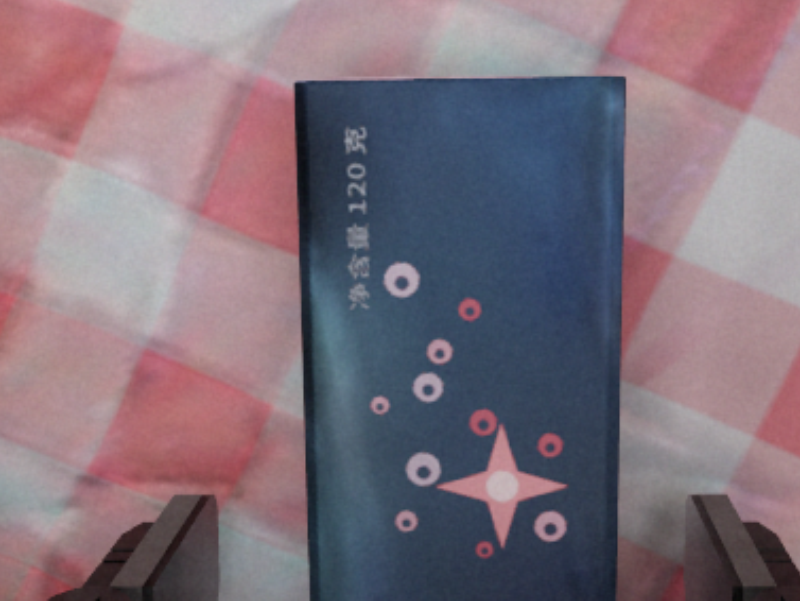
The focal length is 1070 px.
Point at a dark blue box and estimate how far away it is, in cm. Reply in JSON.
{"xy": [476, 355], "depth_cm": 17.5}
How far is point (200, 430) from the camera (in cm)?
21.6
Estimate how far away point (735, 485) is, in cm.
21.7
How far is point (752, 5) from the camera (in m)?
0.207
